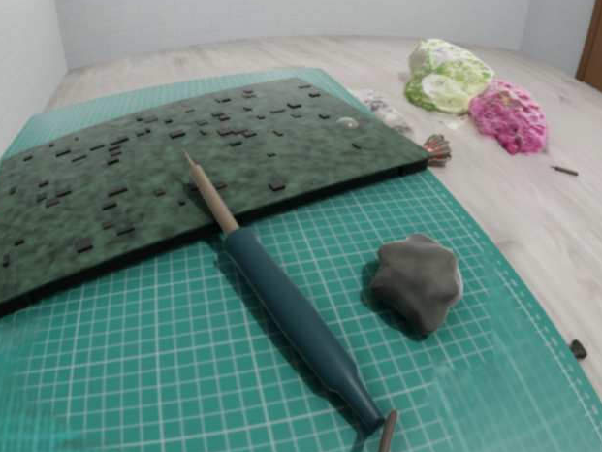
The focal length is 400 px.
(1) Give me the range from the camera to pixel 337,100. Tell me briefly.
Solution: I'd say 16.8 inches.
(2) Give me the range from the camera to pixel 346,152. Tell me briefly.
Solution: I'd say 12.9 inches.
(3) Give me the range from the camera to pixel 47,358. Tell me briefly.
Solution: I'd say 7.1 inches.
(4) Give me the range from the camera to pixel 82,260. Tell me briefly.
Solution: I'd say 8.7 inches.
